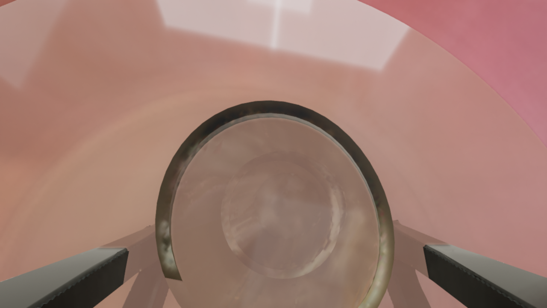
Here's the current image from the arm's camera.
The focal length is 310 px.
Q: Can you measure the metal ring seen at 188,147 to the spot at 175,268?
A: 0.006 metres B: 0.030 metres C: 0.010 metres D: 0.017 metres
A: B: 0.030 metres
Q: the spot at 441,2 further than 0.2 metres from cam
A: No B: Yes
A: A: No
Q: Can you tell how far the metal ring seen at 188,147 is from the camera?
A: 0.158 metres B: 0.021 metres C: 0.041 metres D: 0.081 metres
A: D: 0.081 metres
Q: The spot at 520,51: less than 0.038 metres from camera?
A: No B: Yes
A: A: No
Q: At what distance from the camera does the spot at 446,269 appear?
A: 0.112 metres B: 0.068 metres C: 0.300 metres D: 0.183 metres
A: B: 0.068 metres
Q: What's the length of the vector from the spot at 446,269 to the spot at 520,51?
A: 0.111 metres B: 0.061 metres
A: B: 0.061 metres
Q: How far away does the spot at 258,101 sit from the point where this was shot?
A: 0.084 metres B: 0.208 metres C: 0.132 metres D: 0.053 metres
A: A: 0.084 metres
